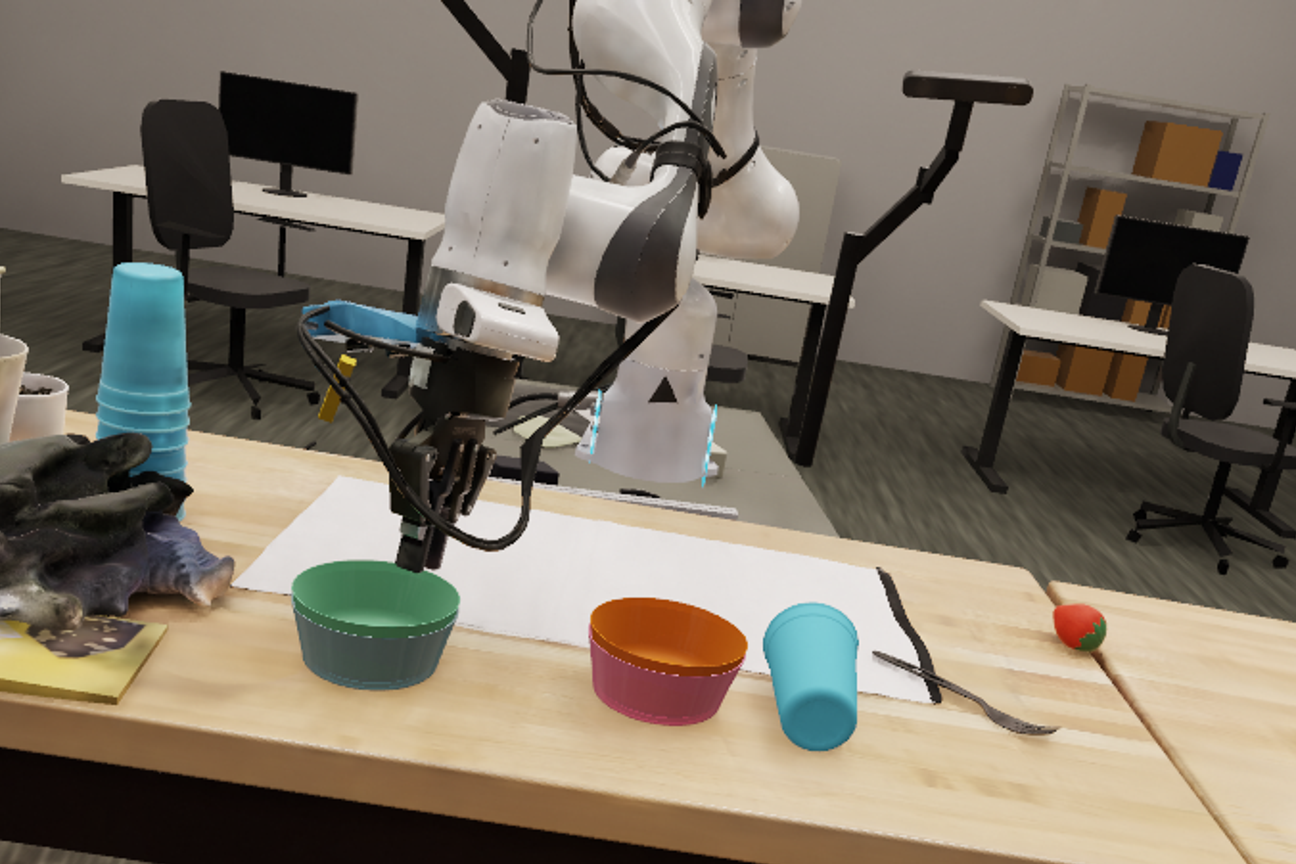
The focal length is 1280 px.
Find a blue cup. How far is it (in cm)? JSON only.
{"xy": [806, 665], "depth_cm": 93.6}
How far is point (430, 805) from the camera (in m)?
0.841
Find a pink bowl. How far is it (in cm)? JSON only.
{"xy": [671, 692], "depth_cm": 91.2}
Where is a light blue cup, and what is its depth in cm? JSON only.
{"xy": [129, 376], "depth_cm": 106.2}
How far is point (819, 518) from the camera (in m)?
2.001
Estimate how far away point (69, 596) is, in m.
0.904
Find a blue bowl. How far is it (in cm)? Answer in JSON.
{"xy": [415, 656], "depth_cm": 90.2}
